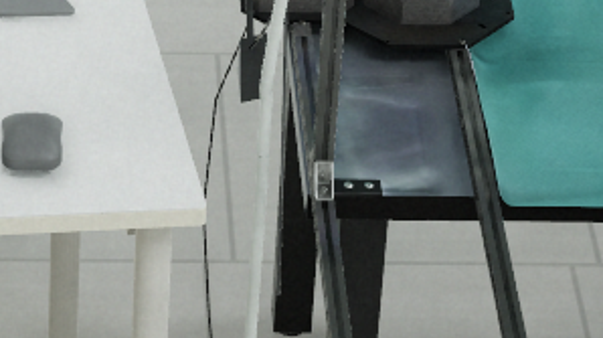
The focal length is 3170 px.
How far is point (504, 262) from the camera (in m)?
3.09
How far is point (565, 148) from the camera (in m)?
3.29
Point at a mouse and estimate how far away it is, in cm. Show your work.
Position in the image: (29, 148)
Opposite edges: (2, 140), (60, 140)
Size in pixels = 60 - 2 = 58 px
Physical size ≈ 5.9 cm
Depth = focal length * physical size / size in pixels = 3170 * 5.9 / 58 = 322.5 cm
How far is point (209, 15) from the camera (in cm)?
481.1
